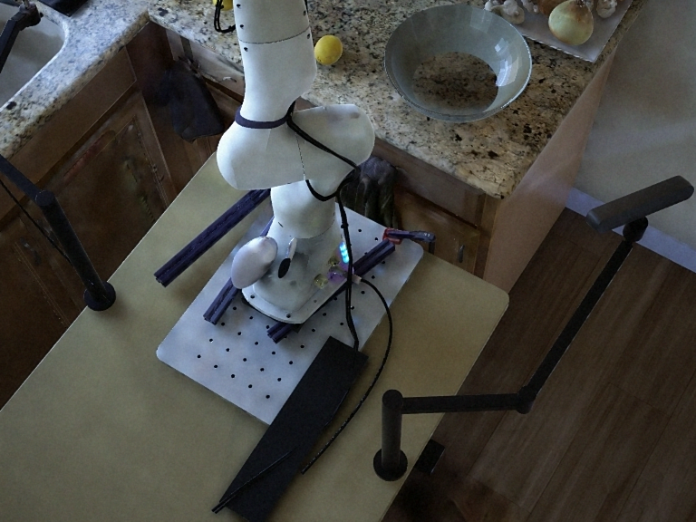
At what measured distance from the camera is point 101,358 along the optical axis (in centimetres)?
175.8

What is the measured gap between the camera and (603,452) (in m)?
2.514

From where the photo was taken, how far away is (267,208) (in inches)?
74.57

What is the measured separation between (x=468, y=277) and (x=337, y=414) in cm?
37.2

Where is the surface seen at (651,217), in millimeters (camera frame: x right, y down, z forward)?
(872, -126, 2720)

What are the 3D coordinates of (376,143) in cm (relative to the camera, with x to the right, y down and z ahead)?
(6.1, -24.9, 200.7)

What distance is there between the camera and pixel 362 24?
6.780ft

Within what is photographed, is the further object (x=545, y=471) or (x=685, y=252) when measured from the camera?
(x=685, y=252)

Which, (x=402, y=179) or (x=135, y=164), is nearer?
(x=402, y=179)

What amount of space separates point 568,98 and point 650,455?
42.28 inches

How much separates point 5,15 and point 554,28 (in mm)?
1278

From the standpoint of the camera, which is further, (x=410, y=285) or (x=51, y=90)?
(x=51, y=90)

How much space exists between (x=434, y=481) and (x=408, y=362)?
0.859 metres

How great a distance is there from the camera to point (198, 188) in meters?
1.939

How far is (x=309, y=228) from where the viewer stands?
164.1cm

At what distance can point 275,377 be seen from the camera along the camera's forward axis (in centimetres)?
171.5

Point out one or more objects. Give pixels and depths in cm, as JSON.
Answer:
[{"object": "dark towel", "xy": [193, 106], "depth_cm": 230.9}, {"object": "yellow lemon", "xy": [324, 46], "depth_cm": 196.9}, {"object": "bowl", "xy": [488, 57], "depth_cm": 196.9}, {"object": "onion", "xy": [567, 14], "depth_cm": 193.7}]

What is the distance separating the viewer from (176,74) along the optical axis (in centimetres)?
223.9
